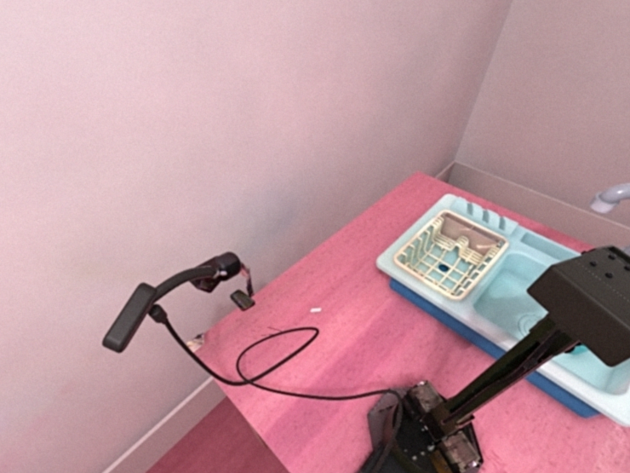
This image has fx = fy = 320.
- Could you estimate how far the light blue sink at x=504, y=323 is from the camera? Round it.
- The light blue sink at x=504, y=323 sits about 0.63 metres away.
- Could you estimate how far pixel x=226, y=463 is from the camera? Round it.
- Pixel x=226, y=463 sits about 1.08 metres away.
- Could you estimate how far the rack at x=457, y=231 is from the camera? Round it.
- The rack at x=457, y=231 sits about 0.72 metres away.
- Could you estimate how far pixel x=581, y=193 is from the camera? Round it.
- Pixel x=581, y=193 sits about 1.64 metres away.
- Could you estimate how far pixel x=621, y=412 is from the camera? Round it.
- Pixel x=621, y=412 sits about 0.47 metres away.
